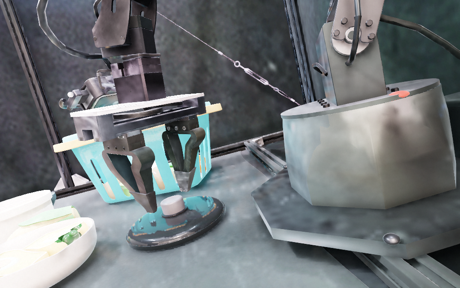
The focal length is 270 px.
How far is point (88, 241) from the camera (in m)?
0.268
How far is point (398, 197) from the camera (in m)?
0.185
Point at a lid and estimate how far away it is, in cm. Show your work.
Position in the image: (201, 213)
Edge pixels: (126, 236), (224, 204)
Size in pixels = √((224 - 126)² + (236 - 204)²) = 103 px
Real size ≈ 11.1 cm
Distance = focal length · real size / size in pixels = 270 · 11.1 / 103 = 29.1 cm
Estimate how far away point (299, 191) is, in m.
0.244
